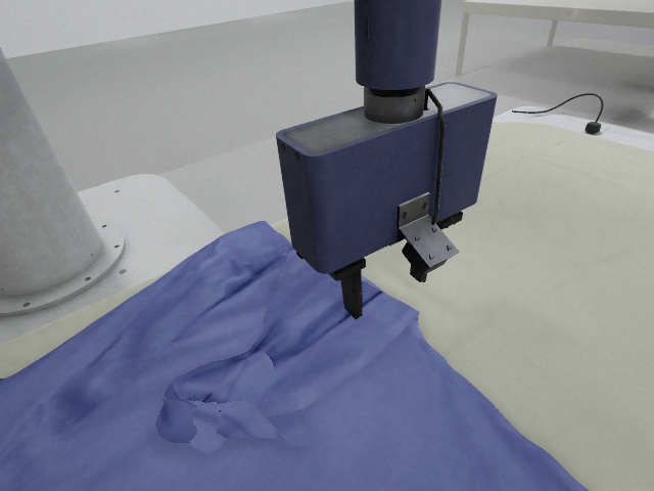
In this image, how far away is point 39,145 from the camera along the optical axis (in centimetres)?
57.1

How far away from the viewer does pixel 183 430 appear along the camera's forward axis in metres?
0.257

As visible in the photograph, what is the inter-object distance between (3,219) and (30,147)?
0.106m

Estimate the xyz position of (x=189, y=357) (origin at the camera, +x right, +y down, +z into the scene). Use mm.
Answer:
(-108, 88, 314)

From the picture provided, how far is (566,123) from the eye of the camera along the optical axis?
1.032m

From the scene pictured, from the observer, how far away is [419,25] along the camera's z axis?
0.203 metres

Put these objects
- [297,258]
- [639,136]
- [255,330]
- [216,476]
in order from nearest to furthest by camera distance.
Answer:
[216,476], [255,330], [297,258], [639,136]

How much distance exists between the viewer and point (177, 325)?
338 millimetres

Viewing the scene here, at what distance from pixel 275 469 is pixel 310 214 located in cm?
15.6

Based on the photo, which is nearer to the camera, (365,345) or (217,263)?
(365,345)

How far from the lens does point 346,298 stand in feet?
1.059

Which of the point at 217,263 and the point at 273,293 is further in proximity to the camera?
the point at 217,263

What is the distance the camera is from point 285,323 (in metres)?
0.331

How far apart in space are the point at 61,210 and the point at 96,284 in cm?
12.7

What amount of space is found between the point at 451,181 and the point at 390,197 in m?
0.056

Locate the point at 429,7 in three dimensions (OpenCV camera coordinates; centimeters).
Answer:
(5.2, -11.9, 20.0)

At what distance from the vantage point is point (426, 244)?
267mm

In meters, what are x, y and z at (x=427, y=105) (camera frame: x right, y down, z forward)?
(0.065, -0.090, 0.258)

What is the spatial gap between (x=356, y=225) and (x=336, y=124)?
6.3cm

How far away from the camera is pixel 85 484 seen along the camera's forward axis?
0.801 feet

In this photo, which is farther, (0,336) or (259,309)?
(0,336)

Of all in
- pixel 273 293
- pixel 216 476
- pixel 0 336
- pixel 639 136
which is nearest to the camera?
pixel 216 476

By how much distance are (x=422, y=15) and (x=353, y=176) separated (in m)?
0.087
